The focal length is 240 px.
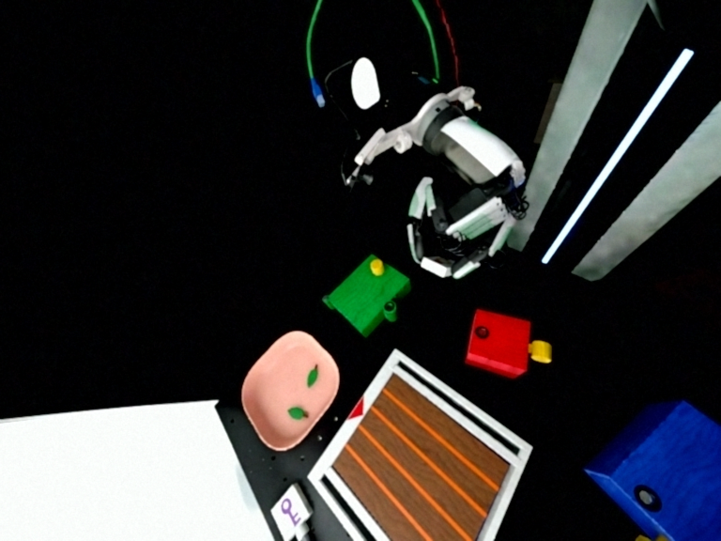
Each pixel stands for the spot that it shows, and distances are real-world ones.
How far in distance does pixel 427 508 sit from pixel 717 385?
32.4cm

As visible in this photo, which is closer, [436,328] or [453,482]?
[453,482]

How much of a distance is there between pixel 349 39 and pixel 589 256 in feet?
2.56

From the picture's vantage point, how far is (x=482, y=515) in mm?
209

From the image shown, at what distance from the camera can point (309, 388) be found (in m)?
0.35

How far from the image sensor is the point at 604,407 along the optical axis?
259 millimetres

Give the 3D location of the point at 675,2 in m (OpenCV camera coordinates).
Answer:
(0.383, -0.326, 0.289)

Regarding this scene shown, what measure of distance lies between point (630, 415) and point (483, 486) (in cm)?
18.0

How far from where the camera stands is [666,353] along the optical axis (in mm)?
269

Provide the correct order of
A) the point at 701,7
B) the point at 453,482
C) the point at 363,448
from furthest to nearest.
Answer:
the point at 701,7
the point at 363,448
the point at 453,482

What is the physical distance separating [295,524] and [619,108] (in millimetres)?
788

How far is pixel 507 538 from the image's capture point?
228mm

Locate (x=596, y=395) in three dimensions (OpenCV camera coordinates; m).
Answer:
(0.263, 0.140, 0.265)

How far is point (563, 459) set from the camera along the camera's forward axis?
0.806 ft

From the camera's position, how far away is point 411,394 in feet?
0.89

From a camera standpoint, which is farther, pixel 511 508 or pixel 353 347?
pixel 353 347

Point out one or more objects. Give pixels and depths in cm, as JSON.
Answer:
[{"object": "large box", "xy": [429, 386], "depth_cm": 29.8}, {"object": "green box", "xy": [359, 303], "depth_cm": 36.6}, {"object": "red box", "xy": [495, 338], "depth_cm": 27.3}, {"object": "white block", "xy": [295, 500], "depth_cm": 27.6}, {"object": "wooden lid", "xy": [406, 441], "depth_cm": 25.0}, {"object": "pink dish", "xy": [284, 392], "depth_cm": 35.5}]

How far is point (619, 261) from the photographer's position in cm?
69.4
